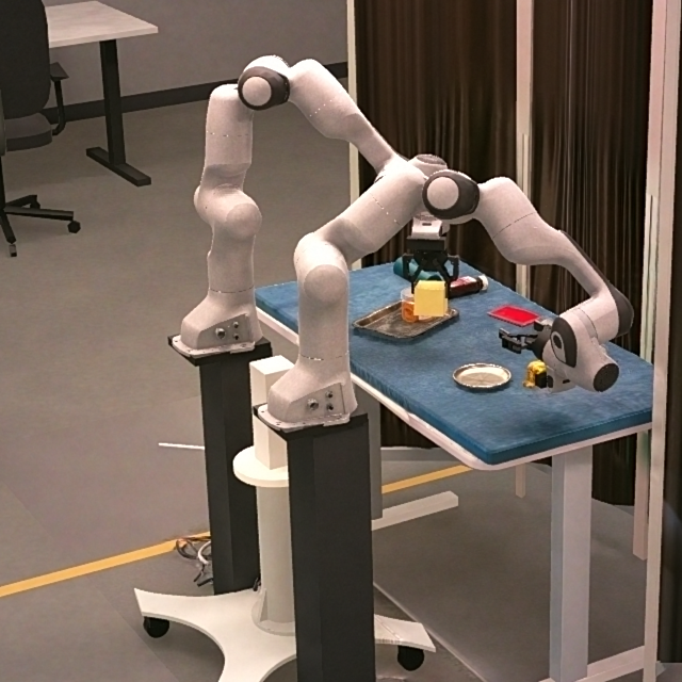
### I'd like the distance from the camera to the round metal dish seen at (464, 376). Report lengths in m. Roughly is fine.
Depth: 4.2m.

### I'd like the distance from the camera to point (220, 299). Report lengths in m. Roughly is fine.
Depth: 4.4m.

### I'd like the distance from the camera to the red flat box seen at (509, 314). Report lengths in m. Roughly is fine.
Depth: 4.6m.

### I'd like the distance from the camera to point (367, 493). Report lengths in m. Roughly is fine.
Depth: 4.1m.

